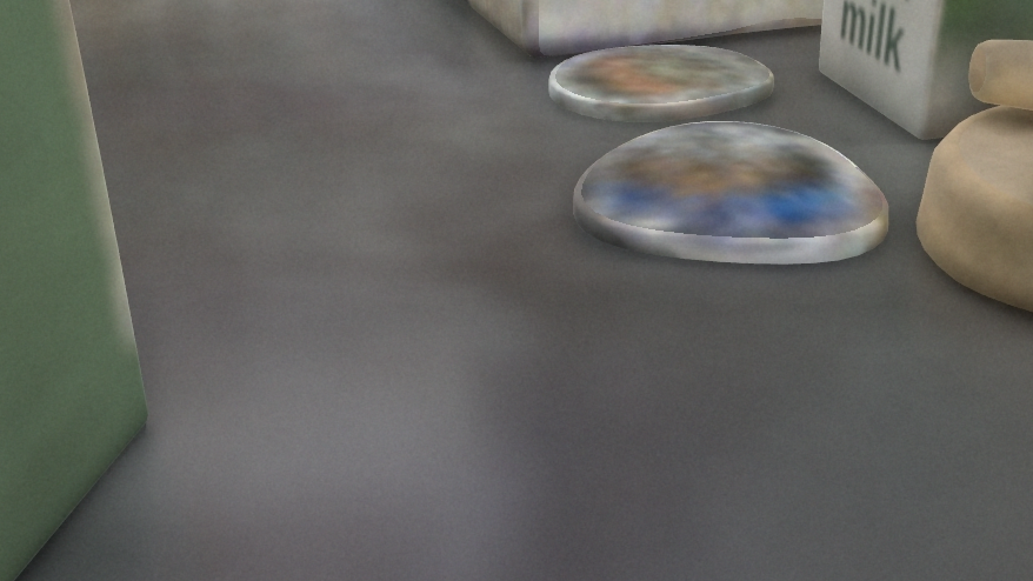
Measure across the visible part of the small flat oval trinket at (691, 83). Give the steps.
Actual size ≈ 5.4 cm
Edges: (548, 83), (773, 83)
Apparent size = 773 − 548 = 225 px
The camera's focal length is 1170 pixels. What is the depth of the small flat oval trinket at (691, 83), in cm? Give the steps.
Depth = focal length × actual size ÷ apparent size = 1170 × 5.4 ÷ 225 = 28.1 cm
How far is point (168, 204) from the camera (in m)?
0.23
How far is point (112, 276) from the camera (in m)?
0.15
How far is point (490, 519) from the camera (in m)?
0.14
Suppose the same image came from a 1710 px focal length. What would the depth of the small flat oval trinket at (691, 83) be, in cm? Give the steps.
Depth = focal length × actual size ÷ apparent size = 1710 × 5.4 ÷ 225 = 41.0 cm
